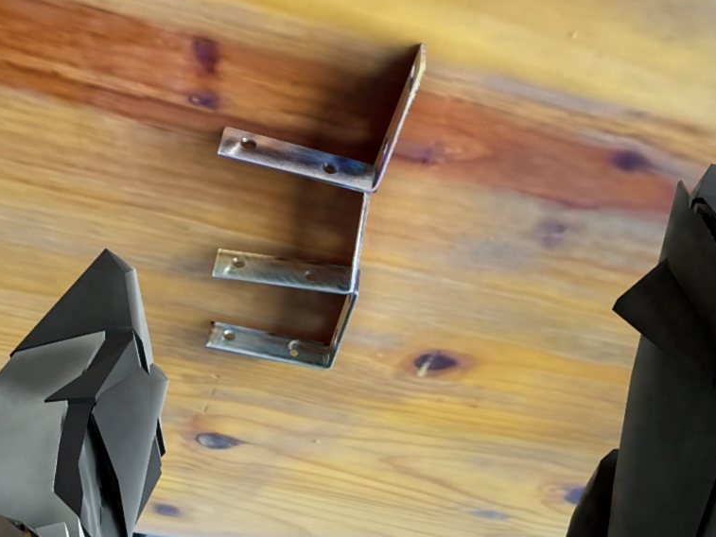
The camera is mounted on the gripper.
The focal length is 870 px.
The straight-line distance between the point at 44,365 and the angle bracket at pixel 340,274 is 29.5 cm.
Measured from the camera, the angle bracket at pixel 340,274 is 38.3 cm away.
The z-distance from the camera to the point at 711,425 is 7.9 cm.
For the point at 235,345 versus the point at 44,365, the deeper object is the point at 235,345.
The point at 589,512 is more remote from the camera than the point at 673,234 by 3.0 cm.
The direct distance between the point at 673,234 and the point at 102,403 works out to 5.9 cm.
